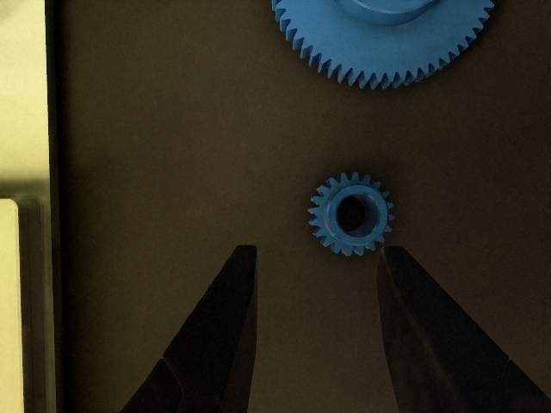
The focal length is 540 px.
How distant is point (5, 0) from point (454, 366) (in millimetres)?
146

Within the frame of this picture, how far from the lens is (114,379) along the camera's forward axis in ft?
0.505

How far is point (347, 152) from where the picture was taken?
154 millimetres

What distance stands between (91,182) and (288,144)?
0.058 meters

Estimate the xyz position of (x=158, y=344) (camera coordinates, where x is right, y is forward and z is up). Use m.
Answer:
(-0.033, 0.154, -0.040)

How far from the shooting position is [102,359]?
154 mm

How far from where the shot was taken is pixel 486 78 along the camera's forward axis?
154 millimetres

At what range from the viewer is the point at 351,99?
15.4cm

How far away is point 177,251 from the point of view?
0.154 metres

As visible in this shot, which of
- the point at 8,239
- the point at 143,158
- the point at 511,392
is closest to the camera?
the point at 511,392

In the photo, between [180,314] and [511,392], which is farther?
[180,314]

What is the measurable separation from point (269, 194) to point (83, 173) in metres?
0.053

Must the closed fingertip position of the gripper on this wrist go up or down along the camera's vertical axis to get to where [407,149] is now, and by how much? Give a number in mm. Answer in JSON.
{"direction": "up", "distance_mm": 28}

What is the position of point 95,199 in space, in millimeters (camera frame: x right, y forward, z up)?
(-52, 154, 2)

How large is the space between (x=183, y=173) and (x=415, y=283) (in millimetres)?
81

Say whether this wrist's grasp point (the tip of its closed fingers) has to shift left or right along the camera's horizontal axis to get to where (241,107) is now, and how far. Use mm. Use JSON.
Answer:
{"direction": "left", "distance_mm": 19}

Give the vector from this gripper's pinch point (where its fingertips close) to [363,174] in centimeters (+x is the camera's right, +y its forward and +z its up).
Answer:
(1.6, 4.1, 2.1)

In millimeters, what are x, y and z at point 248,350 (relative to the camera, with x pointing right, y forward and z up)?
(-5, 95, -25)

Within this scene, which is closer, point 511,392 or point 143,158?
point 511,392

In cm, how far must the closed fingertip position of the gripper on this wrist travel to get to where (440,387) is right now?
4.0

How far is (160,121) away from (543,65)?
0.111m

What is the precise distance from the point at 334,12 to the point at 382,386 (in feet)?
0.345

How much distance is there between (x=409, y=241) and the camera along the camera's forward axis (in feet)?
0.505

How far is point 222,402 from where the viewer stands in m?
0.073

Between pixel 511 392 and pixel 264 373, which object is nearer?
pixel 511 392

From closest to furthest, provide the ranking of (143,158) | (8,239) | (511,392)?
(511,392) < (8,239) < (143,158)

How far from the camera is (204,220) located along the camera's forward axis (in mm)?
154
